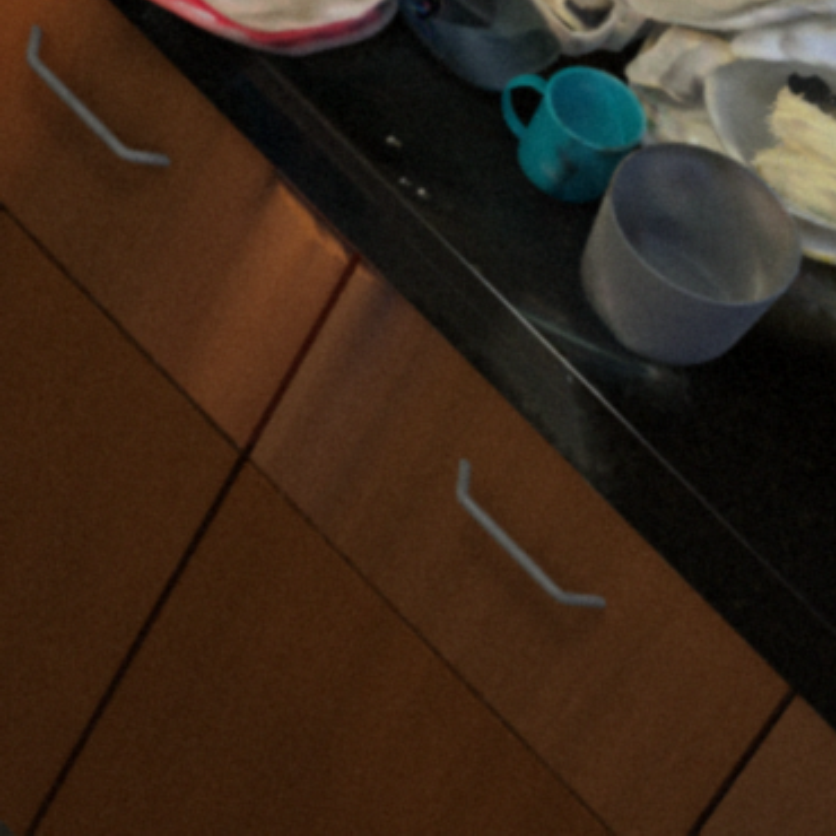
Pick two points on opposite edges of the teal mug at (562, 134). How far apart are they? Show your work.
Actual size ≈ 9.3 cm
Edges: (517, 150), (643, 108)
Size in pixels = √((643 - 517)² + (150 - 108)²) = 133 px
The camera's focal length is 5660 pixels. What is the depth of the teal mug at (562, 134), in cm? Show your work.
Depth = focal length × actual size / size in pixels = 5660 × 9.3 / 133 = 395.8 cm
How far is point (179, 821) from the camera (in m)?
4.29
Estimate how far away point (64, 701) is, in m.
4.32
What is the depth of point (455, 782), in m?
4.08
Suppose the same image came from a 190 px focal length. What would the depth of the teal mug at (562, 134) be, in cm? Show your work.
Depth = focal length × actual size / size in pixels = 190 × 9.3 / 133 = 13.3 cm
